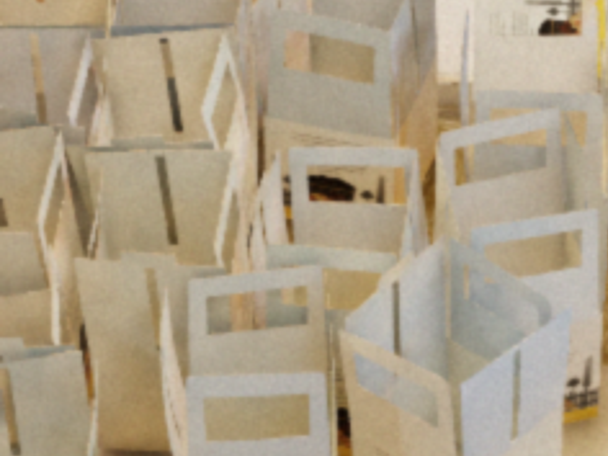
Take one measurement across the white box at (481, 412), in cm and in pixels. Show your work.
Actual size: about 14.9 cm
Opposite edges: (348, 404), (561, 417)
Size in pixels = sqrt((561 - 348)^2 + (417 - 404)^2) = 213 px
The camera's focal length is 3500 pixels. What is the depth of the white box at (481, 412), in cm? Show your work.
Depth = focal length * actual size / size in pixels = 3500 * 14.9 / 213 = 244.8 cm
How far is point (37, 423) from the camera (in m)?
2.319
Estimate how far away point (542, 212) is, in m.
2.519
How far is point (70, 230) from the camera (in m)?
2.465
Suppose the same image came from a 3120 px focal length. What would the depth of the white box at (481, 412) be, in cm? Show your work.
Depth = focal length * actual size / size in pixels = 3120 * 14.9 / 213 = 218.3 cm
